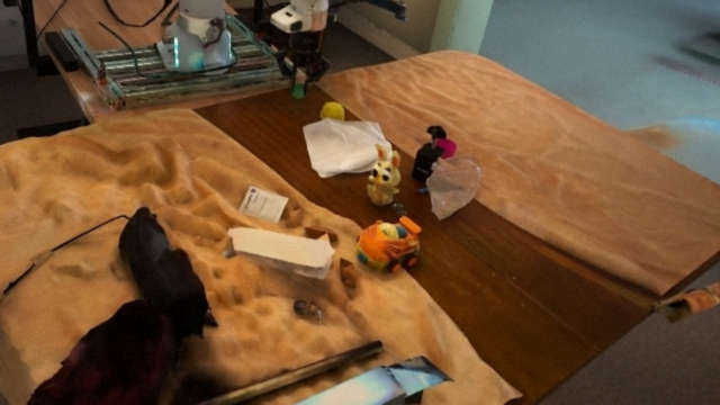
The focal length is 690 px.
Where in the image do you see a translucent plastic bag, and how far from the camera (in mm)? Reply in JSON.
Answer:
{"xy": [461, 182], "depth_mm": 1476}

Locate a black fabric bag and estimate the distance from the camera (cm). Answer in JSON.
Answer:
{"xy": [172, 270], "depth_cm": 107.6}

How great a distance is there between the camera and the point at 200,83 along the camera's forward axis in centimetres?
174.8

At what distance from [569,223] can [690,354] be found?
1.157m

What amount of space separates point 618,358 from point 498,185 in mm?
1028

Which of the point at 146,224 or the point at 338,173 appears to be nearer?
the point at 146,224

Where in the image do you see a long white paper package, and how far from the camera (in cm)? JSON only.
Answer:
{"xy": [313, 263], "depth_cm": 114.4}

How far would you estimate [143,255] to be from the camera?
1.112 meters

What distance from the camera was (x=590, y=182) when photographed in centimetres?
164.4

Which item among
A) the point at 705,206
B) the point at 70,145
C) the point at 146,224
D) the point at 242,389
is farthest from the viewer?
the point at 705,206

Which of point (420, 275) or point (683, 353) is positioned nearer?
point (420, 275)

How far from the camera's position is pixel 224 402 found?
0.949m

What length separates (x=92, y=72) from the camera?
1.708 metres

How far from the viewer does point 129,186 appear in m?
1.338

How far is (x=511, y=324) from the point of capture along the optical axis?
47.61 inches

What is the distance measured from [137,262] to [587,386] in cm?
153.8

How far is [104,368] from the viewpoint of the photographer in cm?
93.4

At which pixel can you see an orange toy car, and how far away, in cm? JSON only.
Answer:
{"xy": [392, 245], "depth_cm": 123.7}

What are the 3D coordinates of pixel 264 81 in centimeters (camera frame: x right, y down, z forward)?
(-25.6, -32.5, 186.4)

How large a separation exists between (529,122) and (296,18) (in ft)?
2.264

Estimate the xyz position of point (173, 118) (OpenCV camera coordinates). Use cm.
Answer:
(-41.8, -18.8, 155.4)
